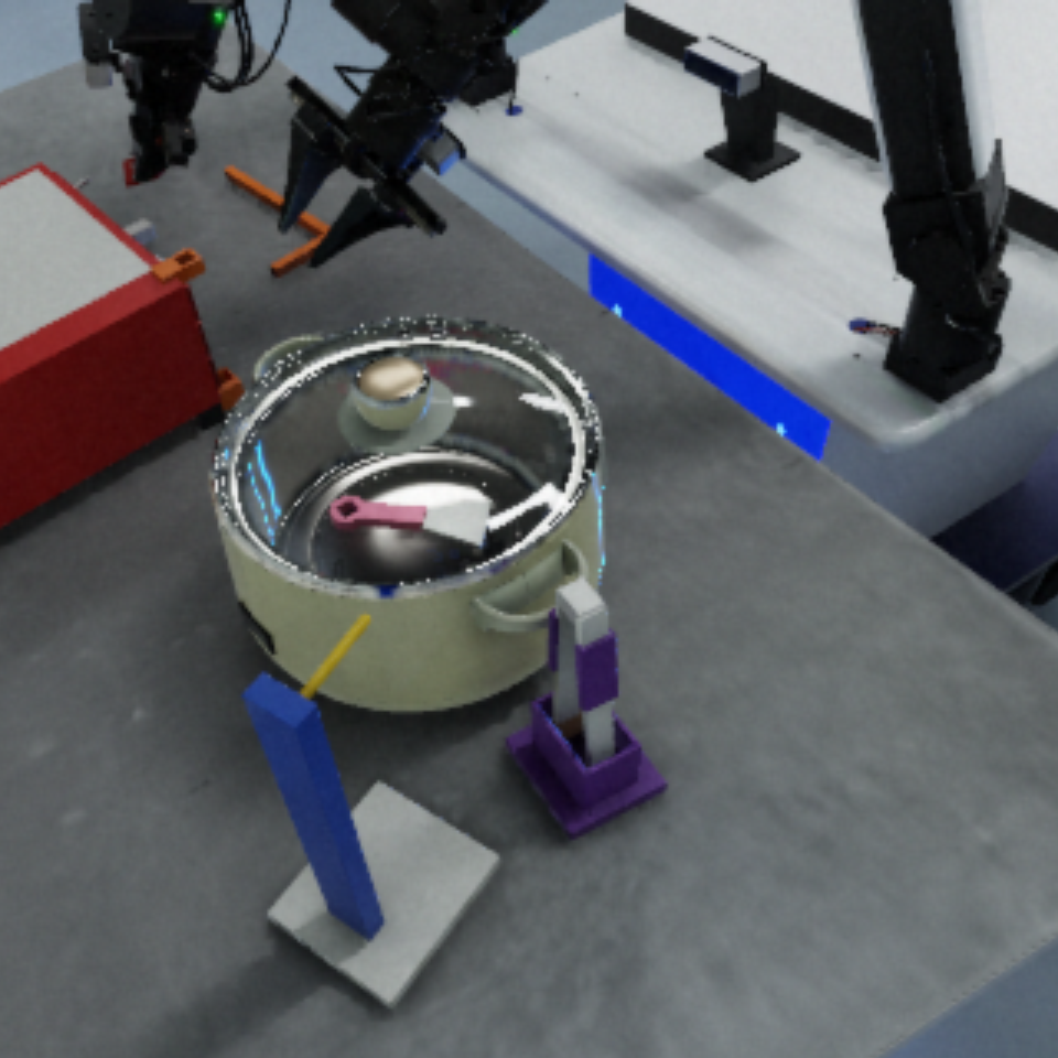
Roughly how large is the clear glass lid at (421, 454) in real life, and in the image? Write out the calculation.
True size ≈ 23.5 cm
Edges: (211, 454), (598, 454)
Size in pixels = 598 - 211 = 387 px
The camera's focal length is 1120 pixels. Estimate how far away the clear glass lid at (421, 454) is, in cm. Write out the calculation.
Depth = focal length * true size / size in pixels = 1120 * 23.5 / 387 = 68.0 cm
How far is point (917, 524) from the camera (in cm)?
142.5
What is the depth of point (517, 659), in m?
0.682
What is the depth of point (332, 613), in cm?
64.1
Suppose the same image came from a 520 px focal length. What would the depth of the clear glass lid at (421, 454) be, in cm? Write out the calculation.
Depth = focal length * true size / size in pixels = 520 * 23.5 / 387 = 31.6 cm
